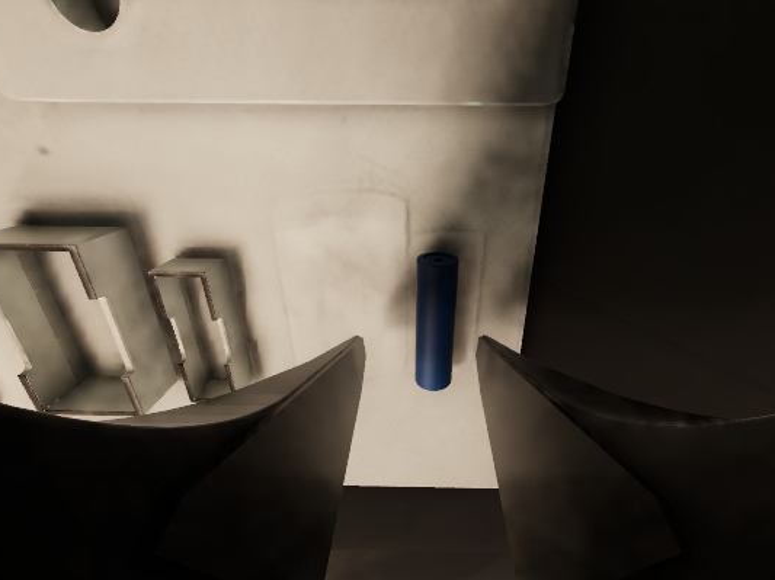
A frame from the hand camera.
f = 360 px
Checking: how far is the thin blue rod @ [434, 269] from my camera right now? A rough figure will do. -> Somewhere near 12 centimeters.
